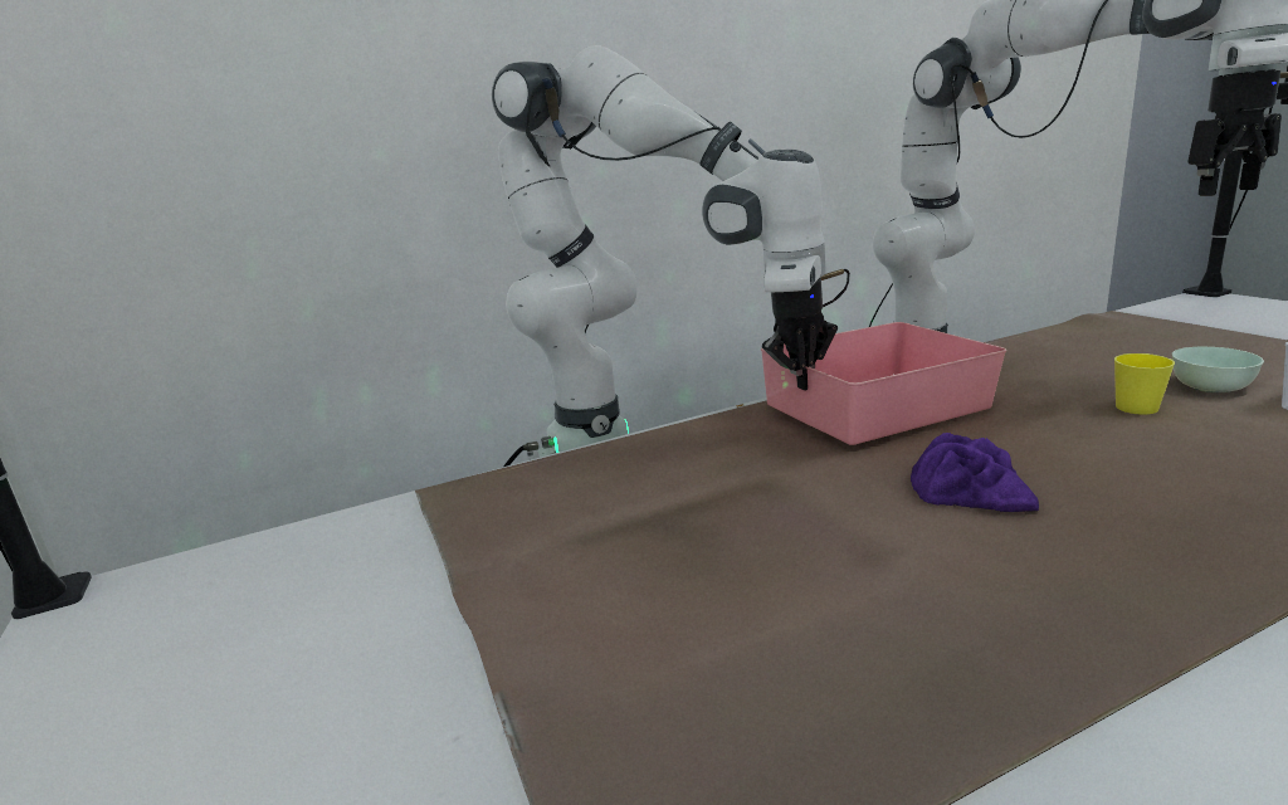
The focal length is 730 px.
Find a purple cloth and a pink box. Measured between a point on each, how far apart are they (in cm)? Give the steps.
Purple cloth: at (947, 468), depth ≈ 93.3 cm
Pink box: at (933, 388), depth ≈ 112.3 cm
Difference in the image plane ≈ 12.1 cm
Depth difference = 112.3 − 93.3 = 19.0 cm
Straight-line distance = √(difference in the image plane² + depth difference²) = √(12.1² + 19.0²) = 22.5 cm
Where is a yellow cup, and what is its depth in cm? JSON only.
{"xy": [1136, 385], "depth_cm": 111.9}
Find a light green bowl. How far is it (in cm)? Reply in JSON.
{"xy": [1218, 365], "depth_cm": 124.1}
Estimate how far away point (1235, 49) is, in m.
0.970
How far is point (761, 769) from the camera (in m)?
0.572
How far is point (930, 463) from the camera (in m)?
0.957
